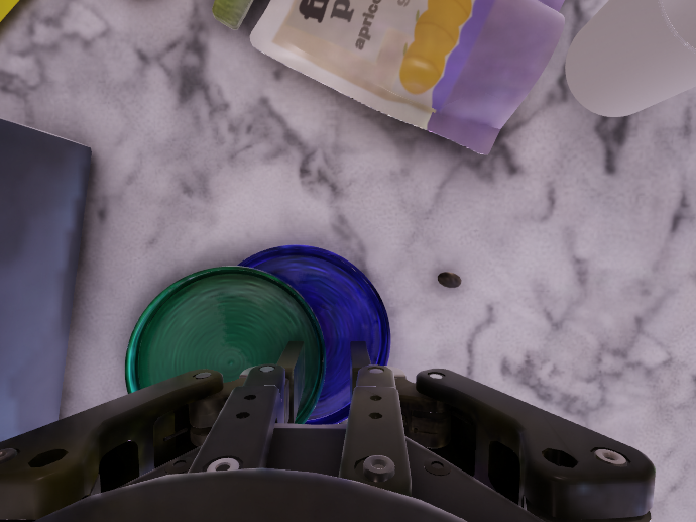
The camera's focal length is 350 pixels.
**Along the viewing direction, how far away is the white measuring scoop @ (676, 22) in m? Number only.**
0.151

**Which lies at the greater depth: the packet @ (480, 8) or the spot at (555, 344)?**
spot at (555, 344)

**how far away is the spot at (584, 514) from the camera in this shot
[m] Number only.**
0.060

